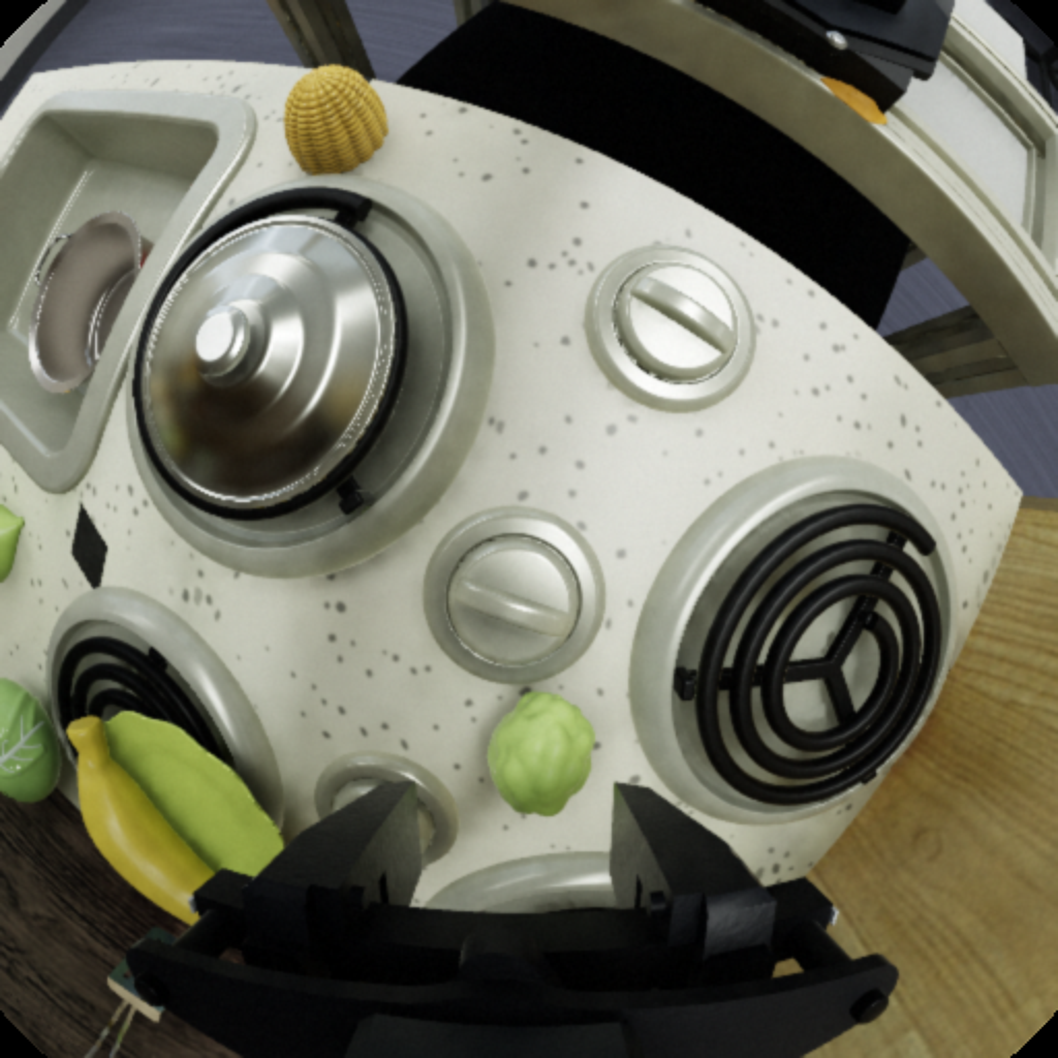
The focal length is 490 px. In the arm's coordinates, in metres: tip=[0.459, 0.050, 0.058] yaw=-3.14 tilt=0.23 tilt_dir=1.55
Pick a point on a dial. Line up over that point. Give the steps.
Dial: pixel (680, 331)
Where the gripper would land: (517, 778)
Offset right in the picture ≈ 0.046 m
Offset up in the picture ≈ 0.122 m
Picture right, in the arm's axes = (cos(yaw), sin(yaw)) = (cos(-3.14), sin(-3.14)) = (-1.000, -0.002)
Picture up, in the arm's axes = (-sin(yaw), cos(yaw)) = (0.002, -1.000)
Move = offset right × picture right + offset up × picture up = 0.046 × (-1.000, -0.002) + 0.122 × (0.002, -1.000) = (-0.046, -0.122) m
New position = tip + move = (0.459, 0.050) + (-0.046, -0.122) = (0.413, -0.072) m
Length of the move = √((-0.046)² + (-0.122)²) = 0.130 m
Lined up before moving (within 0.02 m)? 0.130 ≥ 0.02, so no
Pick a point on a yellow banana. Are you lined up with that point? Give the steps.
Yellow banana: pixel (110, 825)
Where the gripper would land: (517, 778)
Offset right in the picture ≈ -0.146 m
Offset up in the picture ≈ -0.038 m
Picture right, in the arm's axes = (cos(yaw), sin(yaw)) = (cos(-3.14), sin(-3.14)) = (-1.000, -0.002)
Picture up, in the arm's axes = (-sin(yaw), cos(yaw)) = (0.002, -1.000)
Move = offset right × picture right + offset up × picture up = -0.146 × (-1.000, -0.002) + (-0.038) × (0.002, -1.000) = (0.146, 0.038) m
New position = tip + move = (0.459, 0.050) + (0.146, 0.038) = (0.605, 0.088) m
Length of the move = √(0.146² + 0.038²) = 0.151 m
Lined up (within 0.02 m)? 0.151 ≥ 0.02, so no
